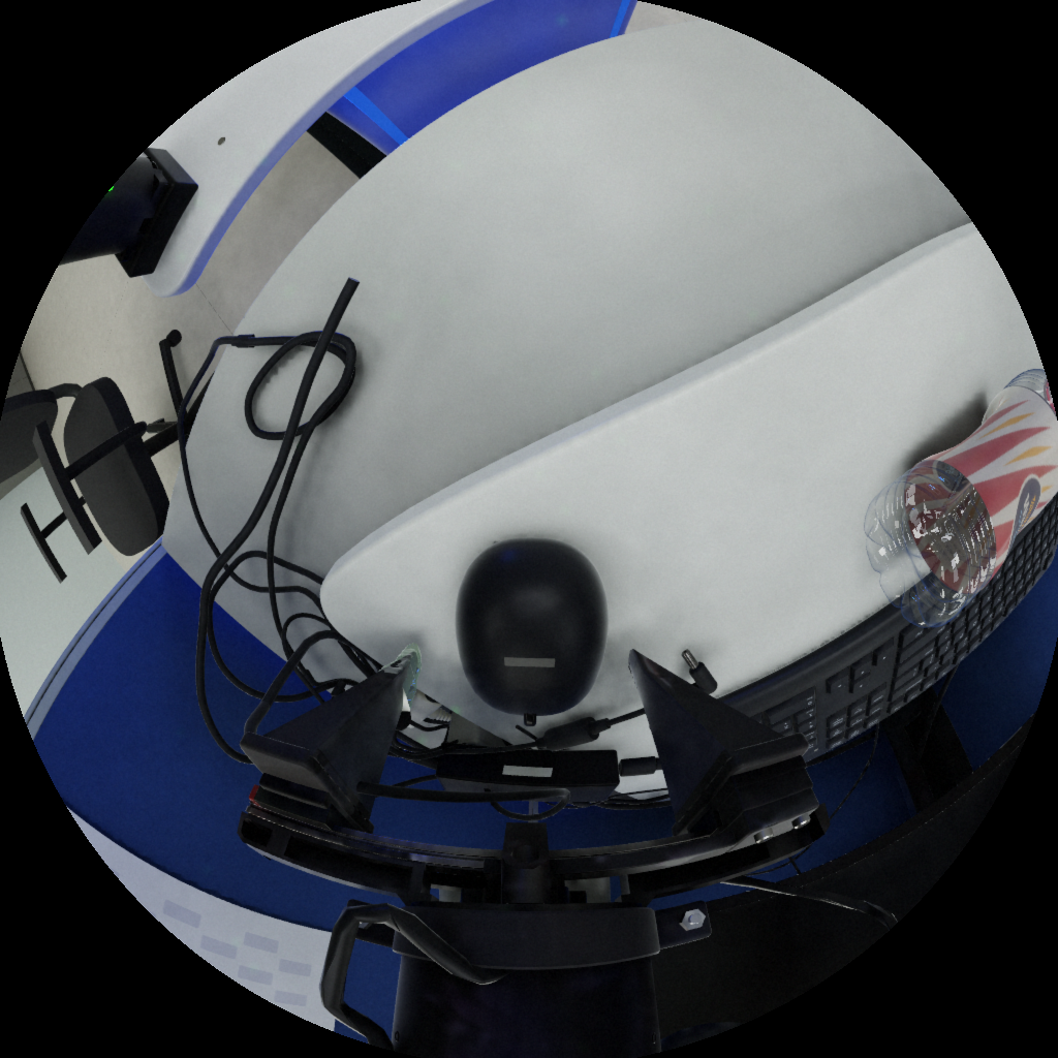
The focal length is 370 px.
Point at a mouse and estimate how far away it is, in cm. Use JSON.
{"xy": [514, 654], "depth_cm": 12.1}
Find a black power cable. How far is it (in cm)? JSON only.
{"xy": [559, 735], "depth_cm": 20.2}
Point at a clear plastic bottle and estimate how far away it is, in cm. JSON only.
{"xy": [928, 515], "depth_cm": 7.6}
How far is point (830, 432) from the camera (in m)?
0.10
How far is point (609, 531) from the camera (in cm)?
13.3
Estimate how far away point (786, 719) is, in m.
0.18
